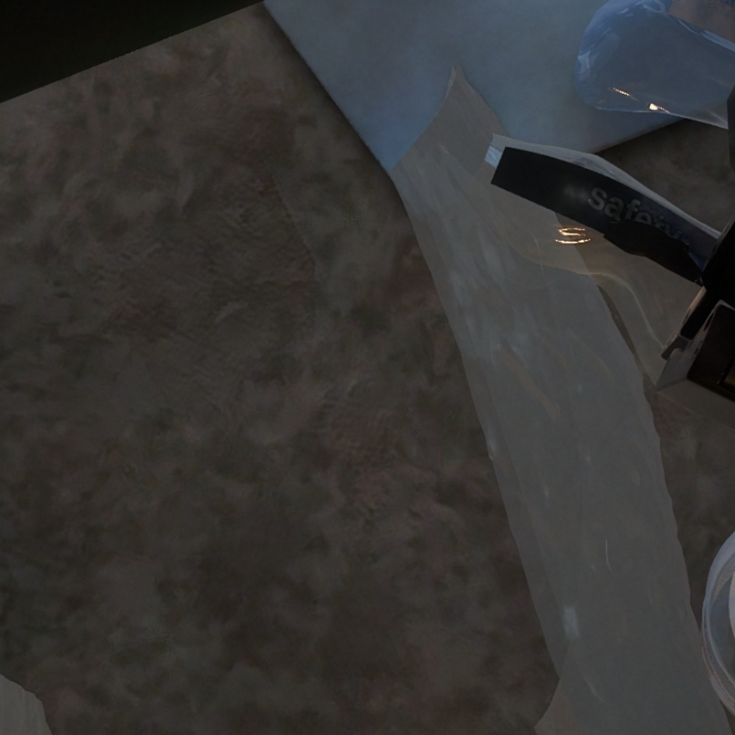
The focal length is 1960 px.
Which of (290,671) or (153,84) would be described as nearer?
(290,671)

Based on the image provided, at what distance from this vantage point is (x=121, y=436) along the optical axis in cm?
70.9

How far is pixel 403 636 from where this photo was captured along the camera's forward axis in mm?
679

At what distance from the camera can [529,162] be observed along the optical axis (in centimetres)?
64.6

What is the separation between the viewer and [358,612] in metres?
0.683

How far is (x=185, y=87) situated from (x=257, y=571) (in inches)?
7.24

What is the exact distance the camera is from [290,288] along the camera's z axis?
710 mm

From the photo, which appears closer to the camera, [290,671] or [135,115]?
[290,671]

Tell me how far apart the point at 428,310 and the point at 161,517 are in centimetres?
12.1

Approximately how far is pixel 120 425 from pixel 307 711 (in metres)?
0.123

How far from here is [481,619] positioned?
67.6 cm

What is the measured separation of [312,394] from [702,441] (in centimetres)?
13.9

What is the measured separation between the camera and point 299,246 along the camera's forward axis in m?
0.713

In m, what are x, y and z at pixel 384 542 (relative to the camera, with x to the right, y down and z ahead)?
(0.006, 0.061, 0.686)

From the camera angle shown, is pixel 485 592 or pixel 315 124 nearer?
pixel 485 592

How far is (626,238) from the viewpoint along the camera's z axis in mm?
635

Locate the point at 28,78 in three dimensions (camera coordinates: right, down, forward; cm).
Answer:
(-10.7, -9.1, 62.0)
